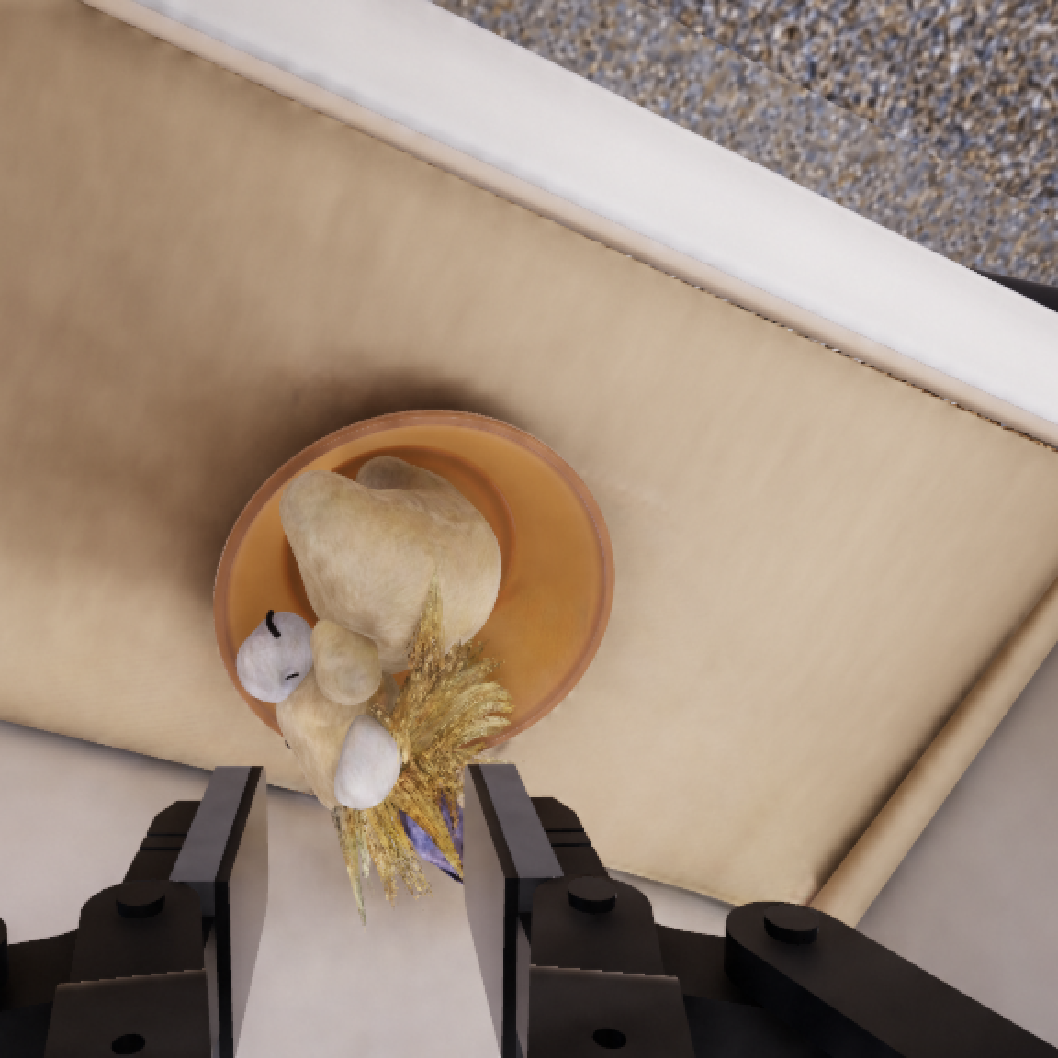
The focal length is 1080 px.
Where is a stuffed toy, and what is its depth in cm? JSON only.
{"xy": [405, 559], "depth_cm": 18.3}
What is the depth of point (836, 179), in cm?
66.3
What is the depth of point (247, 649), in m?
0.207
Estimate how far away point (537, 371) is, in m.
0.223
